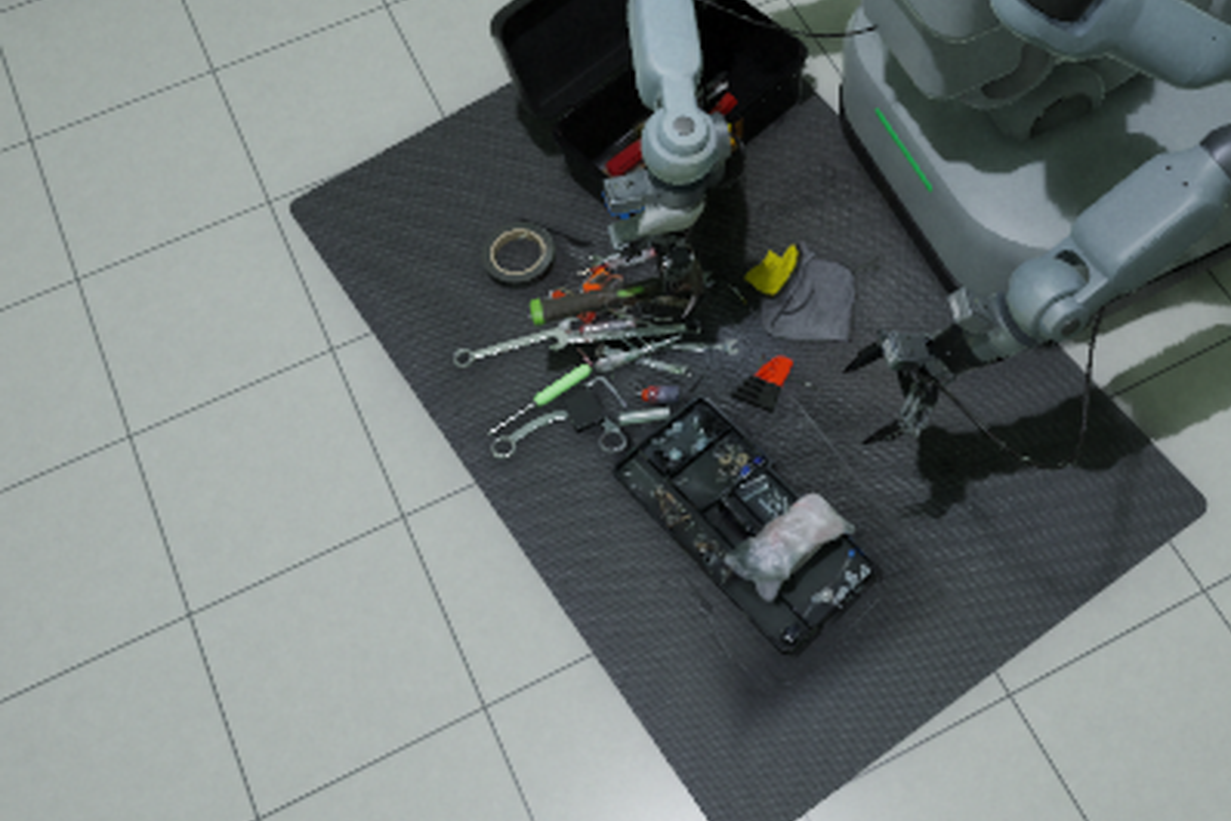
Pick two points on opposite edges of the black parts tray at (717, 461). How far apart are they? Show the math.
Real size: about 16.8 cm
Edges: (698, 564), (785, 481)
Size in the image = sqrt((785 - 698)^2 + (564 - 481)^2) = 120 px
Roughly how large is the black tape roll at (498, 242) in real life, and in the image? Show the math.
Real size: about 11.0 cm
Edges: (481, 256), (554, 256)
Size in the image = 554 - 481 = 73 px
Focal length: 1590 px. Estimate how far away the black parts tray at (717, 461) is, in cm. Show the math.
Distance = focal length * real size / size in the image = 1590 * 16.8 / 120 = 222.6 cm
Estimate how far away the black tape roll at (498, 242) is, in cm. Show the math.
Distance = focal length * real size / size in the image = 1590 * 11.0 / 73 = 239.6 cm
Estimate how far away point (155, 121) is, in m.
2.548
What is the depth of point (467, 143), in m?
2.509
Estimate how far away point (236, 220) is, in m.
2.442
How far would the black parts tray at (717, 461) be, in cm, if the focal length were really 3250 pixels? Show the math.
Distance = focal length * real size / size in the image = 3250 * 16.8 / 120 = 455.0 cm
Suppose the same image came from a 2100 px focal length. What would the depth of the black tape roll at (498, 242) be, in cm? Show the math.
Distance = focal length * real size / size in the image = 2100 * 11.0 / 73 = 316.4 cm
